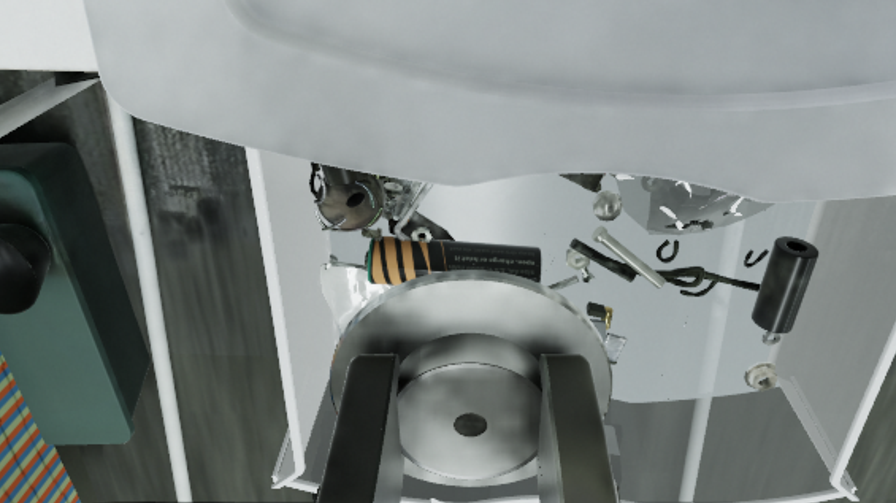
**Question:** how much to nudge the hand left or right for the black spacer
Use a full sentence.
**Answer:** The arm's lateral step to align the jaws with the black spacer is 88 millimetres right.

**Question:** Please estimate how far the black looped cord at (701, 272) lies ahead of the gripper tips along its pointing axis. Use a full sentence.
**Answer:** Along where the gripper points, the separation between its tips and the black looped cord at (701, 272) is 82 millimetres.

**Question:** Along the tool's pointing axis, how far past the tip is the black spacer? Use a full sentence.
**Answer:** For the fingertips to be even with the black spacer, the arm must advance 76 millimetres.

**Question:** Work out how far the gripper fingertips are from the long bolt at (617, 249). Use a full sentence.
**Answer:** The distance separating the long bolt at (617, 249) from the fingertips is 93 millimetres.

